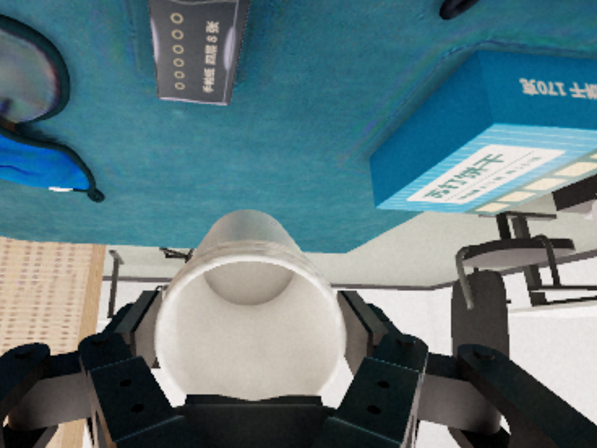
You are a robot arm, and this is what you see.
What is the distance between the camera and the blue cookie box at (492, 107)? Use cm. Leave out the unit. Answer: 25.7
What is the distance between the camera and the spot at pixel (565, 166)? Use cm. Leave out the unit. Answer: 32.3
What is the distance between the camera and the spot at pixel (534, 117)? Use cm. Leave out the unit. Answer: 26.3
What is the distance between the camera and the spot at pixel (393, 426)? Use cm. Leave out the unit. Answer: 7.1
